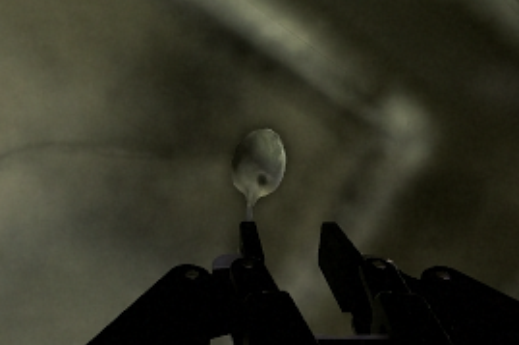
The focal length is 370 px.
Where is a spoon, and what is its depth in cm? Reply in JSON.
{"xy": [265, 162], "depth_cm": 24.9}
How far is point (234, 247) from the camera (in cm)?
26.9
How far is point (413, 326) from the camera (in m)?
0.09
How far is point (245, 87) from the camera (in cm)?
23.4
